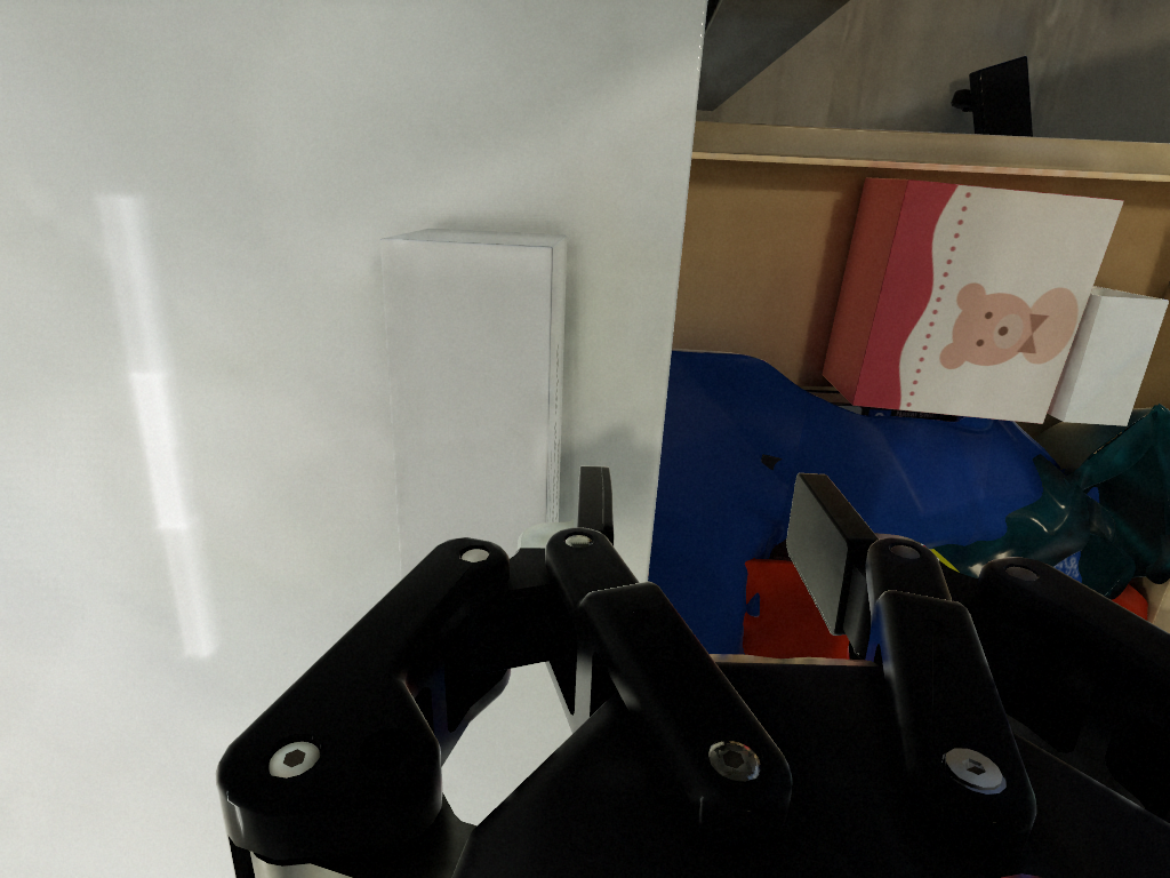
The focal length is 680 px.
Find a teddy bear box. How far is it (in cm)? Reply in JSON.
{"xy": [1003, 281], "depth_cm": 38.5}
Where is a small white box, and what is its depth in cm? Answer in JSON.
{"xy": [1128, 325], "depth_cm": 38.3}
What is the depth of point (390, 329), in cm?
22.5
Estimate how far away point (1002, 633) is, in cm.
11.8
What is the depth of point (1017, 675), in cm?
12.0
